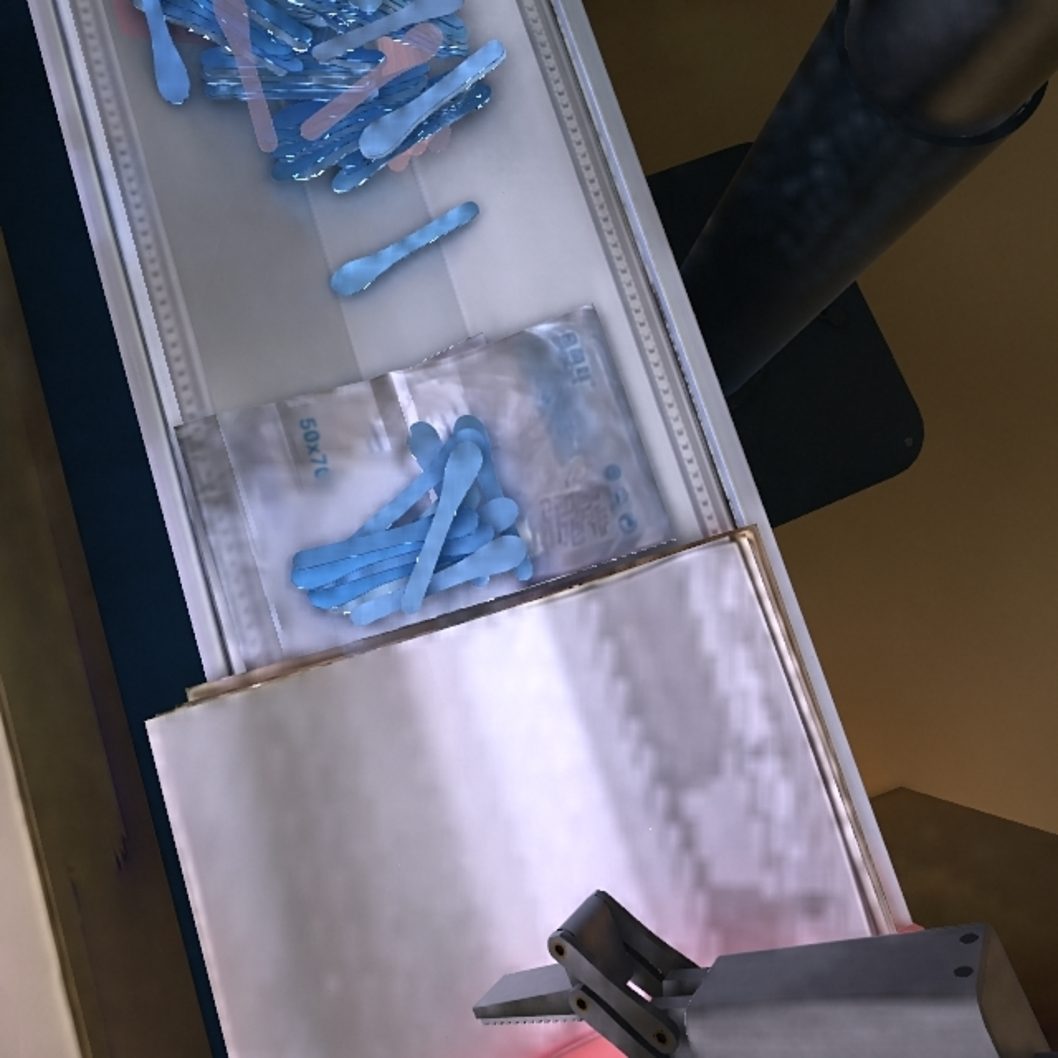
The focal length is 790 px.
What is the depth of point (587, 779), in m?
0.509
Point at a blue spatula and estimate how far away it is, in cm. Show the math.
Location: (347, 276)
Edges: (332, 288), (479, 212)
Size in the image = sqrt((479 - 332)^2 + (288 - 212)^2) = 165 px
Physical size: about 11.9 cm
Distance = focal length * physical size / size in the image = 790 * 11.9 / 165 = 57.0 cm
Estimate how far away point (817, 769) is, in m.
0.476
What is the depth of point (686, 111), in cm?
141.9
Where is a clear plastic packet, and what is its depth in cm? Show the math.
Location: (597, 483)
Edges: (210, 550), (634, 422)
Size in the image = sqrt((634 - 210)^2 + (550 - 422)^2) = 443 px
Physical size: about 28.7 cm
Distance = focal length * physical size / size in the image = 790 * 28.7 / 443 = 51.2 cm
